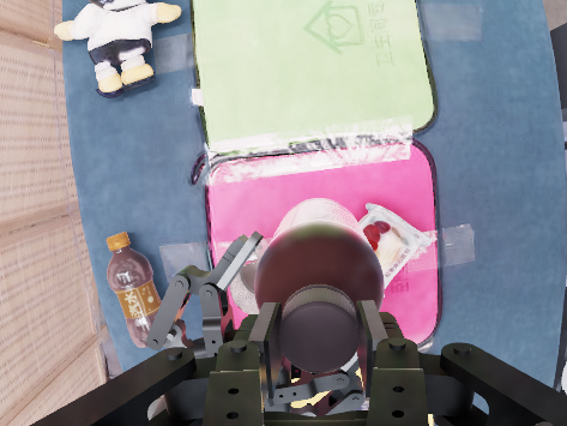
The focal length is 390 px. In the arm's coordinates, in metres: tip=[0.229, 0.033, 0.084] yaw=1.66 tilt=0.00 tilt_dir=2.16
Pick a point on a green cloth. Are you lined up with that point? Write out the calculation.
Green cloth: pixel (285, 30)
Going straight down, the gripper lands at: (320, 238)
Gap right in the image ~ -0.038 m
Gap up in the image ~ 0.231 m
Image right, in the arm's axes = (cos(yaw), sin(yaw)) = (cos(1.66), sin(1.66)) = (-0.089, 0.996)
Image up, in the arm's axes = (-sin(yaw), cos(yaw)) = (-0.996, -0.089)
Move = gap right * image right + gap up * image up = -0.038 * (-0.089, 0.996) + 0.231 * (-0.996, -0.089) = (-0.227, -0.058) m
Goal = tip + move = (0.229, 0.033) + (-0.227, -0.058) = (0.002, -0.025) m
Length of the move = sqrt((-0.227)**2 + (-0.058)**2) = 0.234 m
Lined up (within 0.02 m)? 0.234 >= 0.02, so no
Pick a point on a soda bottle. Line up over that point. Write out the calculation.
Soda bottle: pixel (143, 303)
Going straight down, the gripper lands at: (320, 238)
Gap right in the image ~ -0.230 m
Gap up in the image ~ -0.107 m
Image right, in the arm's axes = (cos(yaw), sin(yaw)) = (cos(1.66), sin(1.66)) = (-0.089, 0.996)
Image up, in the arm's axes = (-sin(yaw), cos(yaw)) = (-0.996, -0.089)
Move = gap right * image right + gap up * image up = -0.230 * (-0.089, 0.996) + (-0.107) * (-0.996, -0.089) = (0.127, -0.220) m
Goal = tip + move = (0.229, 0.033) + (0.127, -0.220) = (0.356, -0.187) m
Length of the move = sqrt(0.127**2 + (-0.220)**2) = 0.254 m
Already lined up (within 0.02 m)? 0.254 >= 0.02, so no
